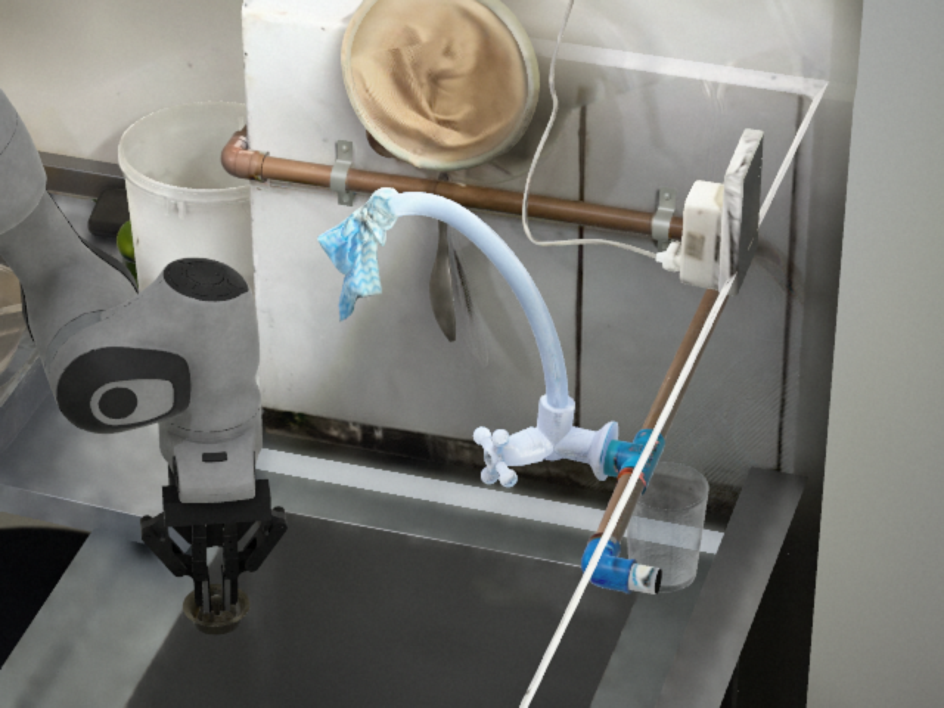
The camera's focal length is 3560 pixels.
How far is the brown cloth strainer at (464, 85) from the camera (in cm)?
326.6
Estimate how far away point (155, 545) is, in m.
3.093
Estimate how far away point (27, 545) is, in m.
3.911
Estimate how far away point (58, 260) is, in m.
2.996
